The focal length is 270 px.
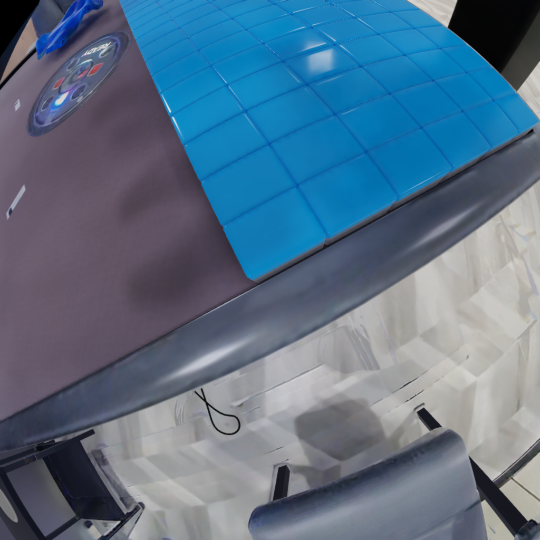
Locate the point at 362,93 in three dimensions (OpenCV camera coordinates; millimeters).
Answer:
(67, -129, 161)

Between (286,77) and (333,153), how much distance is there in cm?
8.1

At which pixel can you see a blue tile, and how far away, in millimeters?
[278, 230], 153 millimeters

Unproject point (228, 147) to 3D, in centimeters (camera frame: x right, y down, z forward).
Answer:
(-2.8, -8.2, 16.7)

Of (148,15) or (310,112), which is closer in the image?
(310,112)

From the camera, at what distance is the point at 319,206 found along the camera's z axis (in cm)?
15.2

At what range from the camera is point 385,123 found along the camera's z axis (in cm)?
15.5

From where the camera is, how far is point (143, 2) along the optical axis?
243 millimetres

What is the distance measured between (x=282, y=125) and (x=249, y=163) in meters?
0.037

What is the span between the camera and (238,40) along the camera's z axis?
0.615 ft

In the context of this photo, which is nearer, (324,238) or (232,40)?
(324,238)

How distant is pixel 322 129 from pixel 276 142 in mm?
33

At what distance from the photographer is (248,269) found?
153 mm

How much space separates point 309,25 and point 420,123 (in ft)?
0.492

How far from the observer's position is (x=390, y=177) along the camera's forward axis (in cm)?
14.9

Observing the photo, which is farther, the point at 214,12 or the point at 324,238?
the point at 214,12

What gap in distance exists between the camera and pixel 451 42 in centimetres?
16.0

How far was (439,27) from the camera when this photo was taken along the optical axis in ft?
0.542
